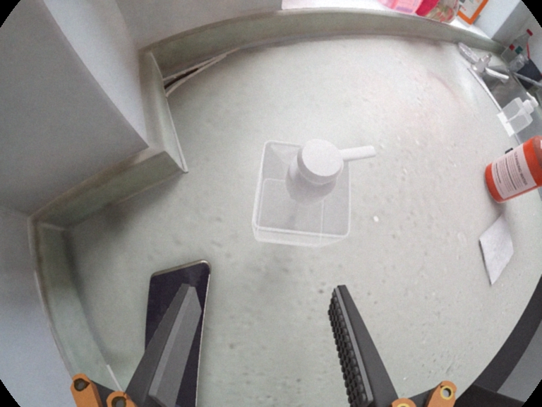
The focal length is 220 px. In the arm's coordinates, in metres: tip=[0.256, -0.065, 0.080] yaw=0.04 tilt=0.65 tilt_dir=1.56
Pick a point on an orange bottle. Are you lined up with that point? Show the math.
Orange bottle: pixel (519, 177)
Going straight down, the gripper lands at: (262, 279)
Offset right in the picture: about 0.352 m
Offset up in the picture: about 0.096 m
Picture right, in the arm's axes = (cos(yaw), sin(yaw)) = (cos(0.04), sin(0.04)) = (0.999, 0.040)
Picture up, in the arm's axes = (-sin(yaw), cos(yaw)) = (-0.040, 0.999)
Move = offset right * picture right + offset up * picture up = 0.352 * (0.999, 0.040) + 0.096 * (-0.040, 0.999) = (0.348, 0.110) m
New position = tip + move = (0.256, -0.065) + (0.348, 0.110) = (0.604, 0.045) m
Distance to move = sqrt(0.348^2 + 0.110^2) = 0.365 m
Lined up (within 0.02 m)? 0.365 >= 0.02, so no
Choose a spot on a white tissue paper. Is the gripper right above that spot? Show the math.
White tissue paper: pixel (498, 233)
Going straight down, the gripper lands at: (262, 279)
Offset right in the picture: about 0.359 m
Offset up in the picture: about 0.027 m
Picture right, in the arm's axes = (cos(yaw), sin(yaw)) = (cos(0.04), sin(0.04)) = (0.999, 0.040)
Picture up, in the arm's axes = (-sin(yaw), cos(yaw)) = (-0.040, 0.999)
Move = offset right * picture right + offset up * picture up = 0.359 * (0.999, 0.040) + 0.027 * (-0.040, 0.999) = (0.358, 0.041) m
New position = tip + move = (0.256, -0.065) + (0.358, 0.041) = (0.614, -0.024) m
Distance to move = sqrt(0.358^2 + 0.041^2) = 0.360 m
Lined up (within 0.02 m)? 0.360 >= 0.02, so no
